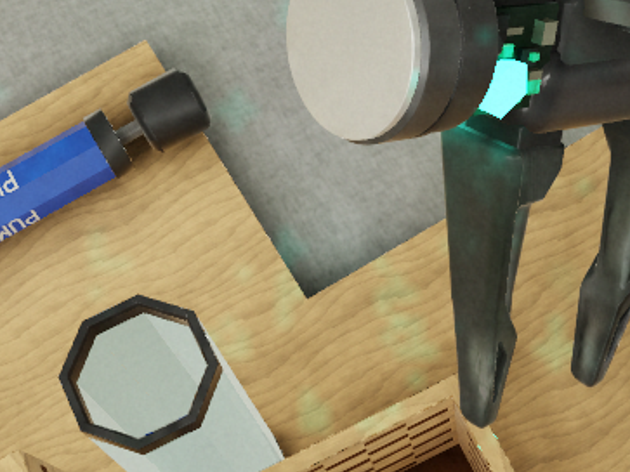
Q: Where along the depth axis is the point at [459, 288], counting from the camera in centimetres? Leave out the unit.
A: 34.1
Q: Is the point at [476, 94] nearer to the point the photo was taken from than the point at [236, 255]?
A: yes
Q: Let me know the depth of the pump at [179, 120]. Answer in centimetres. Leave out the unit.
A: 51.8
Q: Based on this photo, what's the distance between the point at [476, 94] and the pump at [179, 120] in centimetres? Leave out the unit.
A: 24.7
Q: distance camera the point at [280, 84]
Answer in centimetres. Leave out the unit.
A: 56.6
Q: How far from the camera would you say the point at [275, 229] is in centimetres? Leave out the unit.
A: 53.5
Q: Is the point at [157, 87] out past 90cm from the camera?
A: no
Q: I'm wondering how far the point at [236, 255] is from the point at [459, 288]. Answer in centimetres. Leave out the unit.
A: 18.6
